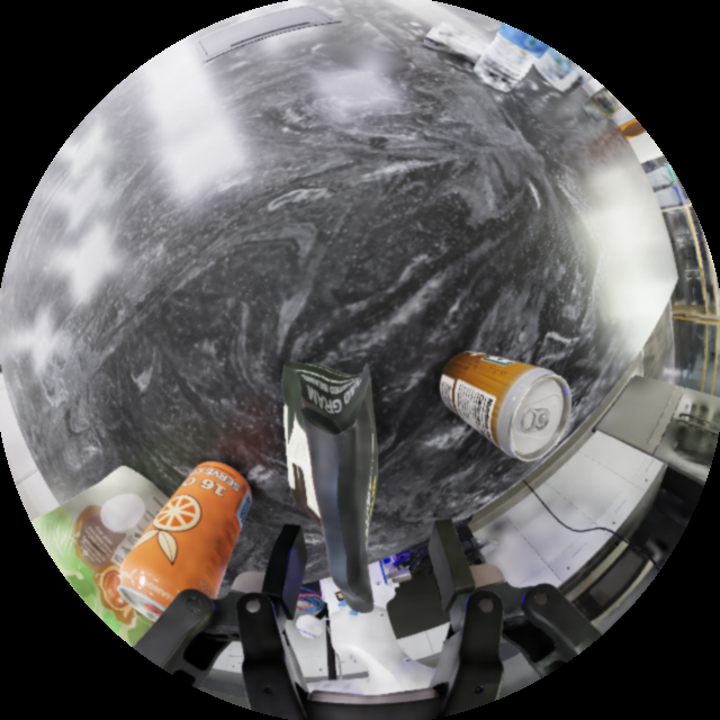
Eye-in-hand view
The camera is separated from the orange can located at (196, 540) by 11.0 cm.
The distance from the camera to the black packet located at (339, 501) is 6.4 cm.
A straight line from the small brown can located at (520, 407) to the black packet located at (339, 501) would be 10.8 cm long.
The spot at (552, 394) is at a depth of 11.8 cm.
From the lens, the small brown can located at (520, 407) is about 11.7 cm away.
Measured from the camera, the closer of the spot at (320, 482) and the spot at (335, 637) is the spot at (320, 482).
